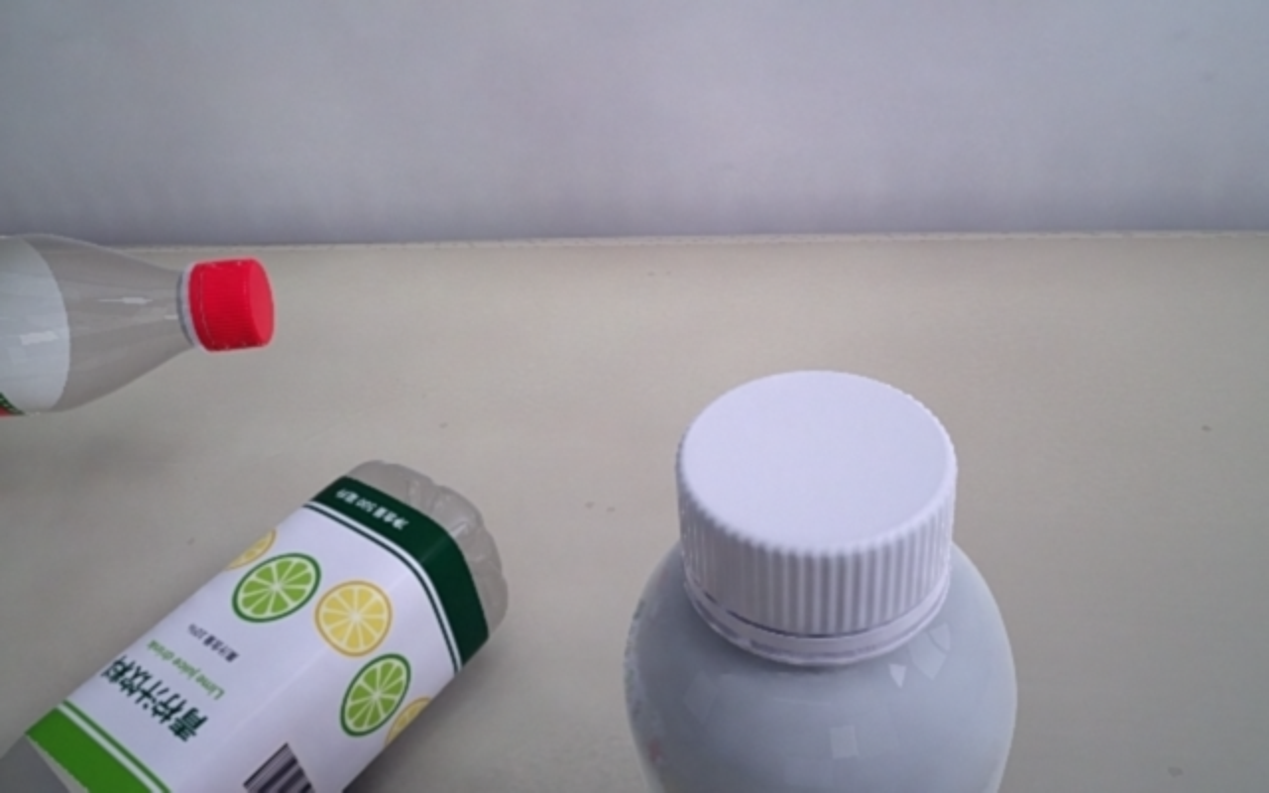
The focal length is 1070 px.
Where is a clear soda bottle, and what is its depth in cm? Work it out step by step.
Position in the image: (96, 322)
Endpoints: (110, 248), (110, 394)
Size in pixels = 394 - 248 = 146 px
Actual size ≈ 4.8 cm
Distance from the camera = focal length * actual size / size in pixels = 1070 * 4.8 / 146 = 35.2 cm
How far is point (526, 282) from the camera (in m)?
0.525
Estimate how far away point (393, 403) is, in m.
0.458
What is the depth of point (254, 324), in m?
0.350
